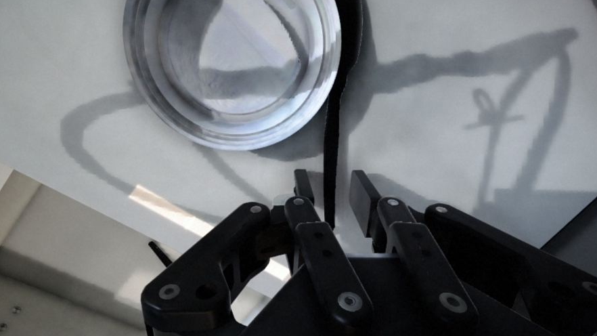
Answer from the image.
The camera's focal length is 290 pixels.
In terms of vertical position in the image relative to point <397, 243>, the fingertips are further up.
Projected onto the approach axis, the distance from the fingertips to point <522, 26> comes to 1 inch.
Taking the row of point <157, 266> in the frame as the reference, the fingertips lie above it.
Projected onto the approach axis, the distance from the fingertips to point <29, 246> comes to 5 inches.
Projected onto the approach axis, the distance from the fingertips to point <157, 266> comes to 5 inches.
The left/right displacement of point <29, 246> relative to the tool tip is 12 inches to the left.
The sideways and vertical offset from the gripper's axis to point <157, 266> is 7 inches to the left and 7 inches down.
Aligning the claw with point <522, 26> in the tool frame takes 4 inches to the right and 3 inches up.
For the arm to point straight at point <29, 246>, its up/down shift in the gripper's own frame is 5 inches down.
